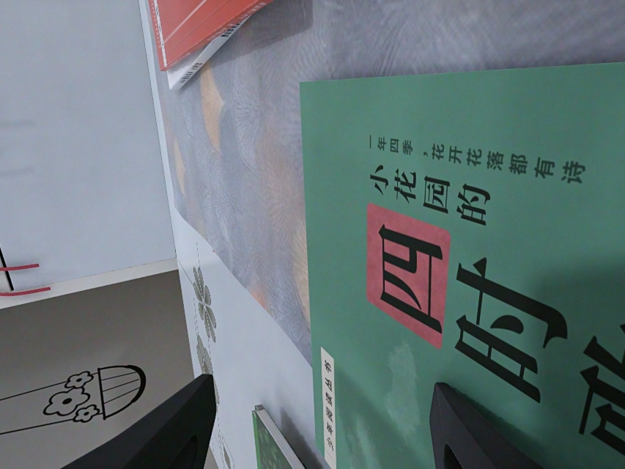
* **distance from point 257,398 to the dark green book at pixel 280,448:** 9.7 cm.
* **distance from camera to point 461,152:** 8.6 cm.
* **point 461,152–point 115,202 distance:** 48.2 cm.
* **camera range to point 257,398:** 32.1 cm.
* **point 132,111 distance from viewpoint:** 46.5 cm.
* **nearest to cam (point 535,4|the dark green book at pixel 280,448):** Point 535,4.
